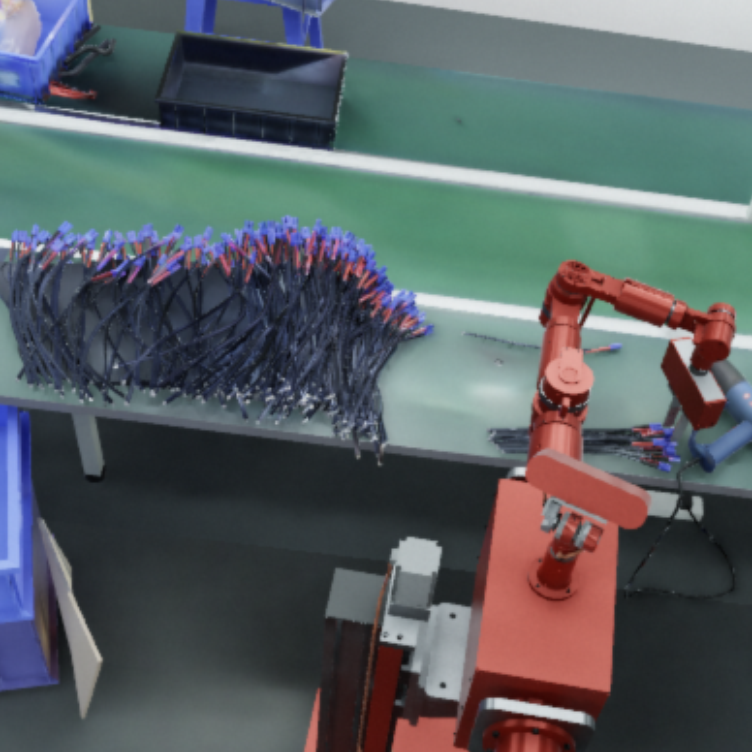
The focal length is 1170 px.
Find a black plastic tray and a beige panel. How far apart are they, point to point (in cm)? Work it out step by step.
Black plastic tray: pixel (216, 80), depth ≈ 279.6 cm
Beige panel: pixel (86, 685), depth ≈ 244.0 cm
Offset in the image plane ≈ 141.6 cm
Depth offset = 279.6 − 244.0 = 35.6 cm
Distance = √(offset in the image plane² + depth offset²) = √(141.6² + 35.6²) = 146.0 cm
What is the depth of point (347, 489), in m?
3.080
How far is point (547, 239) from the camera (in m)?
2.611
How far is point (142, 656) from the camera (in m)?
2.736
